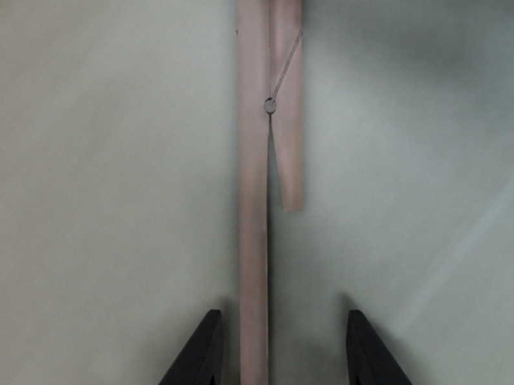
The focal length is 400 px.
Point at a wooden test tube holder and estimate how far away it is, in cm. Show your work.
Pixel: (268, 31)
Opposite edges: (238, 146), (301, 146)
Apparent span = 301 - 238 = 63 px
Real span ≈ 1.7 cm
Distance = focal length × real span / apparent span = 400 × 1.7 / 63 = 10.8 cm
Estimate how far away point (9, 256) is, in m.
0.12
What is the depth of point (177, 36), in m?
0.12
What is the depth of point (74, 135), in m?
0.12
